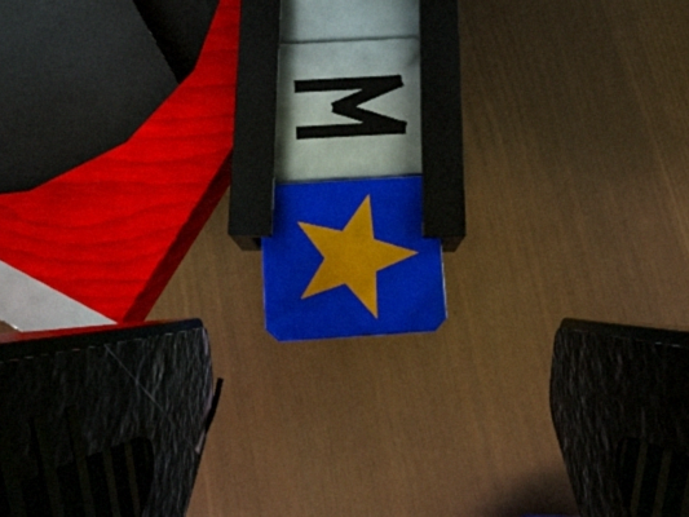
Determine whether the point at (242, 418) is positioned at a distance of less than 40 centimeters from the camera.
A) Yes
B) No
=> A
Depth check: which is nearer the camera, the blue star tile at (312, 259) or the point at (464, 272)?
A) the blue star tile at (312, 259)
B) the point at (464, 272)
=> A
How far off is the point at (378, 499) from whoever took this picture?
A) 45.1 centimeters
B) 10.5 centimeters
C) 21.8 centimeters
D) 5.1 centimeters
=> C
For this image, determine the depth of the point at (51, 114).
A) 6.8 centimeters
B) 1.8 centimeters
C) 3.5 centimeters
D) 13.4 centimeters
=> D
